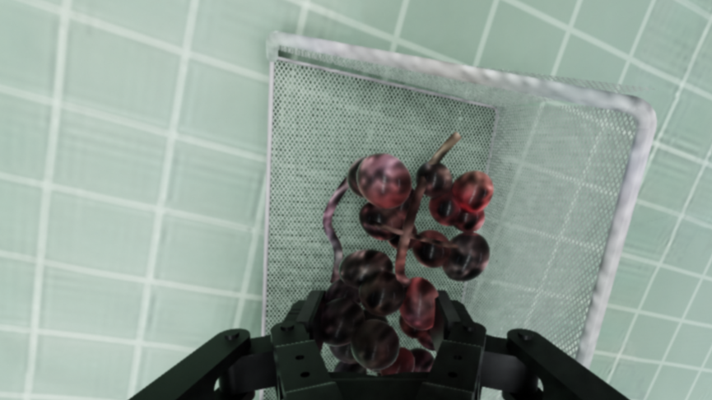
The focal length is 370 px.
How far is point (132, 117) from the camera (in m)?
0.176
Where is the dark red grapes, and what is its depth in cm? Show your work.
Pixel: (365, 337)
Opposite edges: (334, 252), (490, 255)
Size in the image = sqrt((490 - 334)^2 + (255 - 252)^2) = 156 px
Physical size ≈ 7.3 cm
Distance from the camera = focal length * physical size / size in the image = 370 * 7.3 / 156 = 17.3 cm
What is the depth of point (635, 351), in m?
0.297
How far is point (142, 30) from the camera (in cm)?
16.8
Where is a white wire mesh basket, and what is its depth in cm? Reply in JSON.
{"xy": [550, 90], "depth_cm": 12.3}
